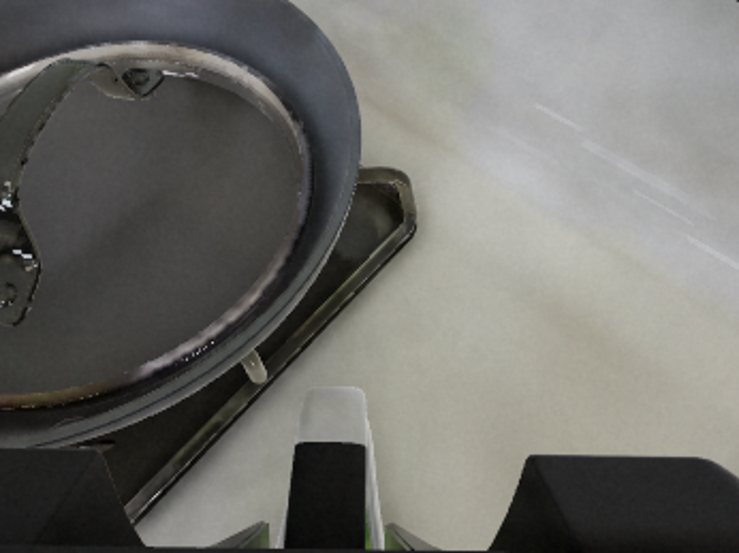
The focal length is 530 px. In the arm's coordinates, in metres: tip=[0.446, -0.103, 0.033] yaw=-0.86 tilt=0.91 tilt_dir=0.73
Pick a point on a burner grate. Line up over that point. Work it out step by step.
Burner grate: at (268, 370)
Where the gripper would land: (329, 537)
Gap right in the picture ≈ -0.027 m
Gap up in the picture ≈ 0.060 m
Picture right, in the arm's axes = (cos(yaw), sin(yaw)) = (cos(-0.86), sin(-0.86)) = (0.652, -0.758)
Picture up, in the arm's axes = (-sin(yaw), cos(yaw)) = (0.758, 0.652)
Move = gap right · picture right + gap up · picture up = -0.027 · (0.652, -0.758) + 0.060 · (0.758, 0.652) = (0.028, 0.060) m
Target = tip + move = (0.446, -0.103) + (0.028, 0.060) = (0.474, -0.043) m
Length of the move = √(0.028² + 0.060²) = 0.066 m
Already lined up (within 0.02 m)? 0.066 ≥ 0.02, so no
